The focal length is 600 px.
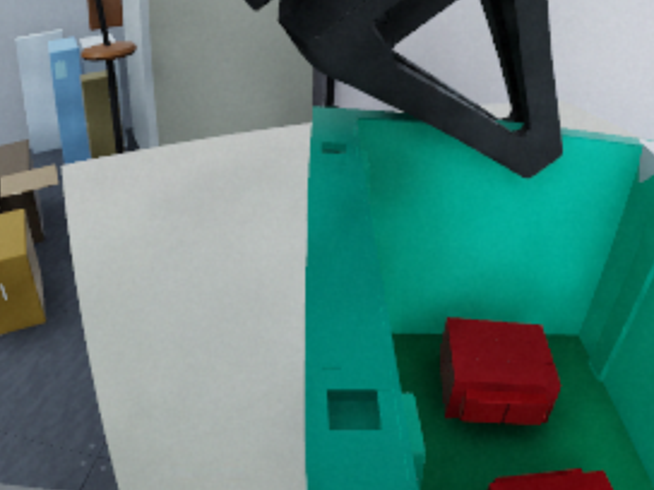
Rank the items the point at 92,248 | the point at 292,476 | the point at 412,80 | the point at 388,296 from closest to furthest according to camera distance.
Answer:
1. the point at 412,80
2. the point at 388,296
3. the point at 292,476
4. the point at 92,248

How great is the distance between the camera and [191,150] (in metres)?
0.678

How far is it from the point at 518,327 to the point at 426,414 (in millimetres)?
40

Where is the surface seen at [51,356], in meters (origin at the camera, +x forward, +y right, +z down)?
(1.501, -0.751, 0.294)

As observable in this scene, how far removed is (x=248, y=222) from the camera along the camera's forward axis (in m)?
0.532

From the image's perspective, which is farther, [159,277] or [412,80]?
[159,277]

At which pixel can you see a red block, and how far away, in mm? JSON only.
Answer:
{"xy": [520, 366], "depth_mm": 165}

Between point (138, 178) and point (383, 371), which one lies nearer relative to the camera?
point (383, 371)

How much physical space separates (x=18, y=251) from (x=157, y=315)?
1.315 metres

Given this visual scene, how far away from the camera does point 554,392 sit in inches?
6.29

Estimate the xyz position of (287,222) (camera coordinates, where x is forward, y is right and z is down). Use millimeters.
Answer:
(533, -35, -20)

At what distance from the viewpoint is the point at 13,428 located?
50.07 inches

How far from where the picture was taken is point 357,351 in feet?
0.272

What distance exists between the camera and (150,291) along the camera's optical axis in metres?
0.438

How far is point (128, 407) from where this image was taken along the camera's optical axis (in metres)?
0.337

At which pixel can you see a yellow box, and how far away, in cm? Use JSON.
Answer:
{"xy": [20, 275], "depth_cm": 151.7}

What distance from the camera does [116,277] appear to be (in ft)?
1.489

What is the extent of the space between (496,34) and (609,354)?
0.354 ft
